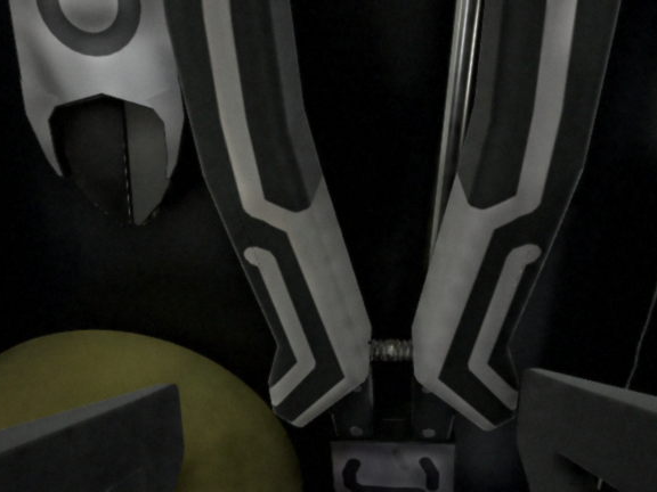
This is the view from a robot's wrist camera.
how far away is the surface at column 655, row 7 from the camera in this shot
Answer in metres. 0.091 metres
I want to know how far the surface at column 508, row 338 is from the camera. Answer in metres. 0.082 metres
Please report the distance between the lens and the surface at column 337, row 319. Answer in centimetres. 8.3 centimetres
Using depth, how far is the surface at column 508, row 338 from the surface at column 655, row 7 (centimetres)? 6.9 centimetres
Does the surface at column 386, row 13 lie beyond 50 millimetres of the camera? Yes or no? yes
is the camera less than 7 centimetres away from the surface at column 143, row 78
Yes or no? no
